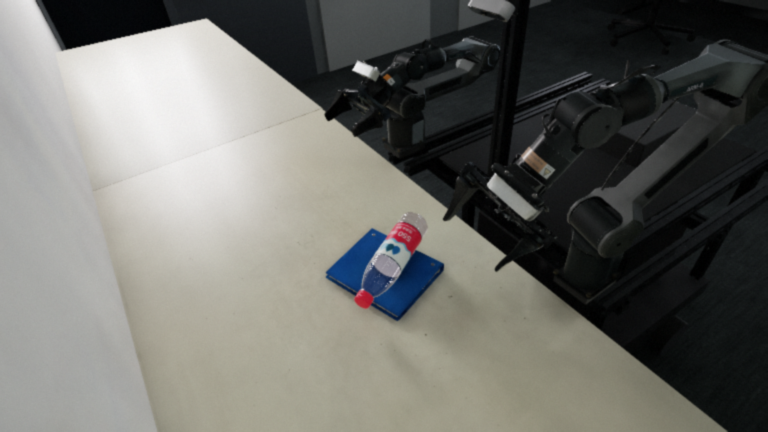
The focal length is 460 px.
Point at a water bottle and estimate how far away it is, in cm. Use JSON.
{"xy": [392, 259], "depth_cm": 85.7}
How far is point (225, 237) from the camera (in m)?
1.046
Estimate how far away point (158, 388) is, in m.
0.769
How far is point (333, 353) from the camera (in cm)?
79.8
